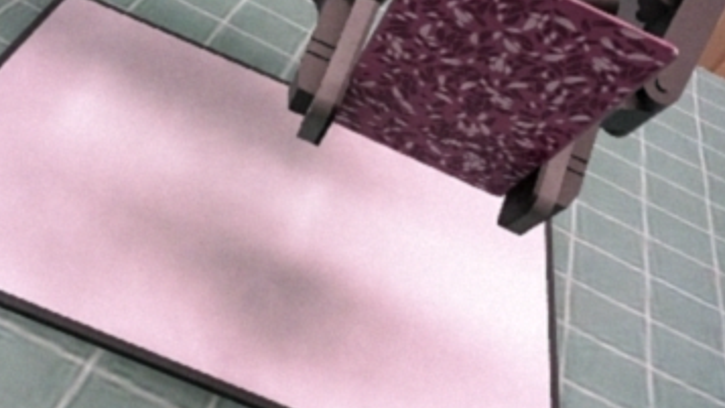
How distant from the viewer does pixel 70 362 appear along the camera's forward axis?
1.041ft

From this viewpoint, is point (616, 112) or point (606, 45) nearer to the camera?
point (606, 45)

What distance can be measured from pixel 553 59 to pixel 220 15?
373mm

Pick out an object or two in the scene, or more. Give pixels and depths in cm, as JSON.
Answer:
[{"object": "white board", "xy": [362, 331], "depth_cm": 38.7}, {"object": "playing card", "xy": [512, 70], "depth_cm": 21.1}]

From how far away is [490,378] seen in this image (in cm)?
39.8

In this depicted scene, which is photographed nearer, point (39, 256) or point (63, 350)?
point (63, 350)

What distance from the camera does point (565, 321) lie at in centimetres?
45.7

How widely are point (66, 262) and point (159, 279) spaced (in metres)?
0.04

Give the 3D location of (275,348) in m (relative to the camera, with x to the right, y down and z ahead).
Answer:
(-0.036, 0.059, 0.359)

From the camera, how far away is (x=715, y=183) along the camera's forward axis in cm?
64.3

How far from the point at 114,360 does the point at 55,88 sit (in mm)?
160

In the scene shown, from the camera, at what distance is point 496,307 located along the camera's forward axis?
0.44m

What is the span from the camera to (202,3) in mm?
545

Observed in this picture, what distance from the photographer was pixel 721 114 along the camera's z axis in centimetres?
73.9

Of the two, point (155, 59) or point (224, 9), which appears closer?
point (155, 59)

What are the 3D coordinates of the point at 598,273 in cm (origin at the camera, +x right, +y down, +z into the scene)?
(12.9, 3.8, 50.2)

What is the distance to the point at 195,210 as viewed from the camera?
40.0 centimetres

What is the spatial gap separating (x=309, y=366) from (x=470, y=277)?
0.12m
